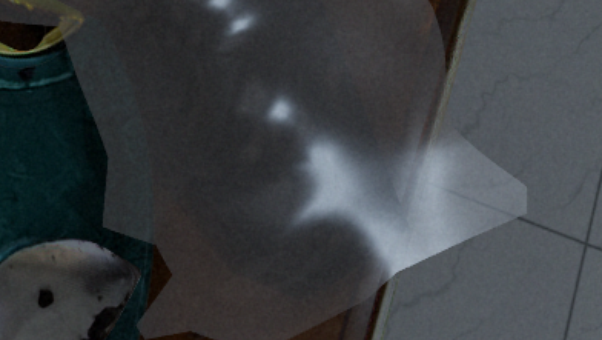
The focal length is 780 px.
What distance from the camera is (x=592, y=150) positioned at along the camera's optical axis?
117.7 centimetres

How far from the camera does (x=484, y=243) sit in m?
1.126

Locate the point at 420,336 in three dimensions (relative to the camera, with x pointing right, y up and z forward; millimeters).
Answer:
(166, -229, 1086)

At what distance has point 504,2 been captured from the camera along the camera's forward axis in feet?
4.001

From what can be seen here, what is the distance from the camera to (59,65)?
0.947 feet

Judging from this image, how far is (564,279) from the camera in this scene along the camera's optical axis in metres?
1.126

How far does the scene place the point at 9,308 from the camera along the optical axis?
0.267m

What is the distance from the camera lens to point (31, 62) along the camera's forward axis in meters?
0.289

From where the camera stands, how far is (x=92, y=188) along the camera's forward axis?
283mm

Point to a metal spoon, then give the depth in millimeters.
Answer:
(37, 305), 264 millimeters

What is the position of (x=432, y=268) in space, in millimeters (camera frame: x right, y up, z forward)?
(188, -139, 1110)
